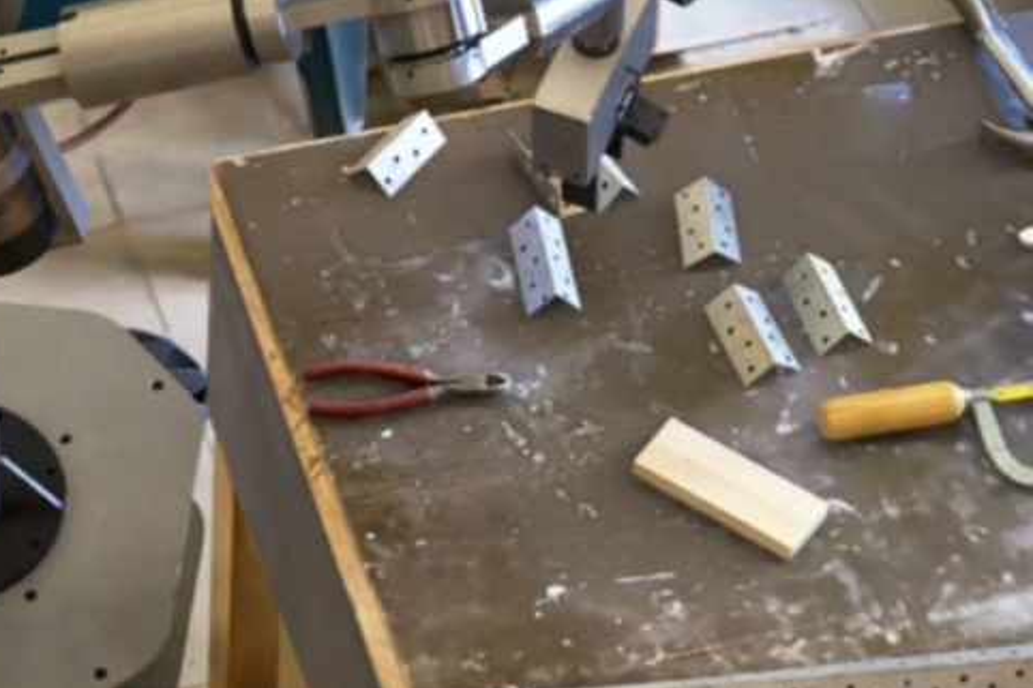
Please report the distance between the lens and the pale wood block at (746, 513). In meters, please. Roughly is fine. About 2.3 metres.
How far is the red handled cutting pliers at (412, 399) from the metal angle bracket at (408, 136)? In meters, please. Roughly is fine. About 0.3 metres.
